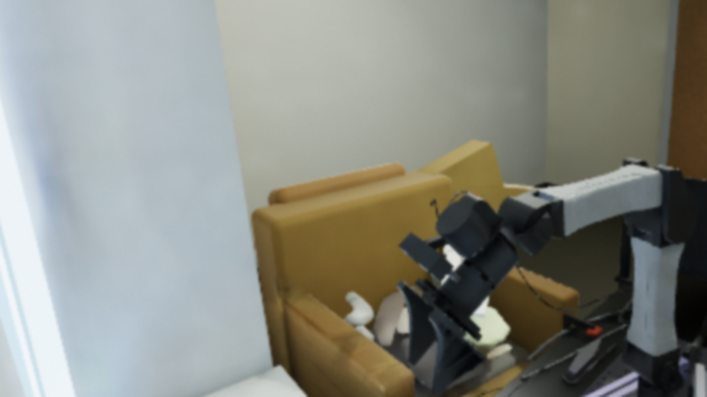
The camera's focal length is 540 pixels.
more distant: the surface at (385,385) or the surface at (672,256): The surface at (385,385).
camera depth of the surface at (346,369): 1.44 m.
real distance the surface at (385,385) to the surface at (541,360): 0.37 m.
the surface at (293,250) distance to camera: 1.71 m.
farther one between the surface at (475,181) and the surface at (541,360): The surface at (475,181).
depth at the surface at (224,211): 1.09 m.
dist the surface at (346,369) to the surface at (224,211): 0.60 m.
